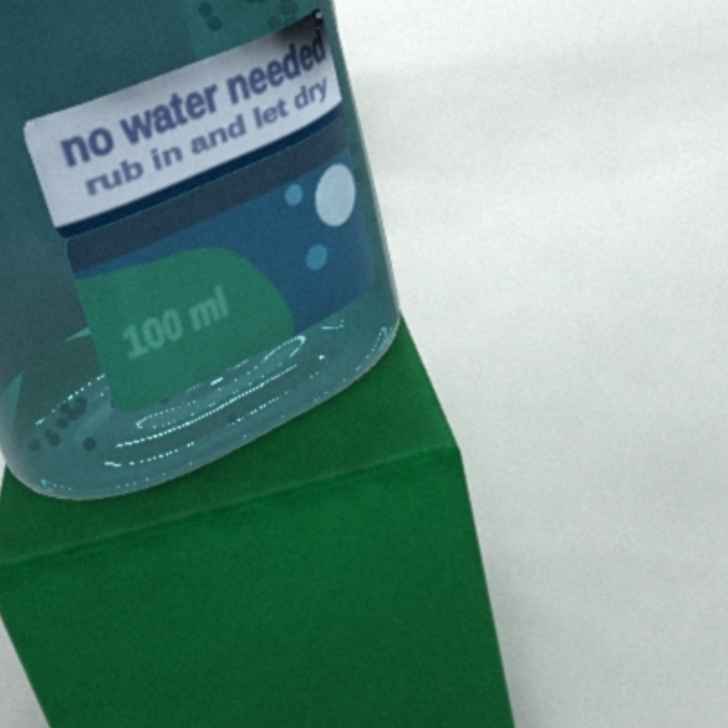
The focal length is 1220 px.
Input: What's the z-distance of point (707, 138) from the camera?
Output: Looks like 30.5 centimetres.
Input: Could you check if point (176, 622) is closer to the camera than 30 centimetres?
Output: yes
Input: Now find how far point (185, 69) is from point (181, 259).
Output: approx 1.8 centimetres
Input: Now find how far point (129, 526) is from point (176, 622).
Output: I'd say 1.2 centimetres.
